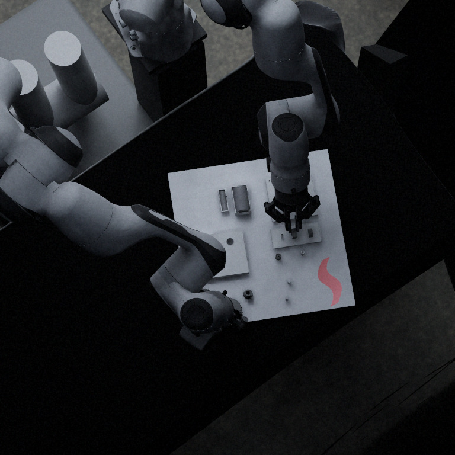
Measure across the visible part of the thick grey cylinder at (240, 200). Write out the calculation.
Real size ≈ 6.2 cm
Edge pixels: (238, 186), (242, 211)
Apparent size = √((242 − 238)² + (211 − 186)²) = 25 px
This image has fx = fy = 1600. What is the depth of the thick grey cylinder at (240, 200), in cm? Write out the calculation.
Depth = focal length × real size / apparent size = 1600 × 6.2 / 25 = 396.8 cm
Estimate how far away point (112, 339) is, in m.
3.698
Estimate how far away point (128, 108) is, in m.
4.378
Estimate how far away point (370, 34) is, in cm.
468.9
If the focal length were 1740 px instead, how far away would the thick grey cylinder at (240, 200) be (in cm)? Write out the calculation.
Depth = focal length × real size / apparent size = 1740 × 6.2 / 25 = 431.5 cm
